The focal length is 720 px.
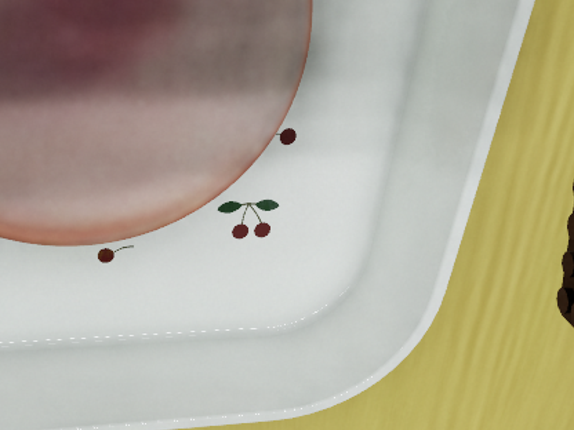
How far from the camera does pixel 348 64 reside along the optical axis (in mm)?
143

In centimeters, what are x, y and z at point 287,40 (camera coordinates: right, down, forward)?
(0.0, -3.1, 13.2)

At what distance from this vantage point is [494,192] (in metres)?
0.175

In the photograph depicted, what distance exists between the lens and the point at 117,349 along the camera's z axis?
0.519 feet

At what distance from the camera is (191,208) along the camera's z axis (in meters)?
0.143

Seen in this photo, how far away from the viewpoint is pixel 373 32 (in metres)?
0.141

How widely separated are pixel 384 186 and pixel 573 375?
102mm

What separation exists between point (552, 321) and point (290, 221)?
90mm

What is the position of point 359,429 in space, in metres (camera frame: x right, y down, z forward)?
(0.020, 0.061, 0.204)

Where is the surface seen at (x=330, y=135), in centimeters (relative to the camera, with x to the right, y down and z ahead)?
(0.9, -1.6, 14.9)

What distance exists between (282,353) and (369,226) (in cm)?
3.6

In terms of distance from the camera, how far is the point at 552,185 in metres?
0.179

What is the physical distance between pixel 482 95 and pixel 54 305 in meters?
0.095

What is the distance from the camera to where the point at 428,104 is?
0.473ft

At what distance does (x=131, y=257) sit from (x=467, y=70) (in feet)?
0.248

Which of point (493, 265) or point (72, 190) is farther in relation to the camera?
point (493, 265)

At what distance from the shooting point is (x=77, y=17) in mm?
119

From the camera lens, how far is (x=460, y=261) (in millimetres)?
183

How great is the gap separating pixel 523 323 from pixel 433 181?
7.3 centimetres
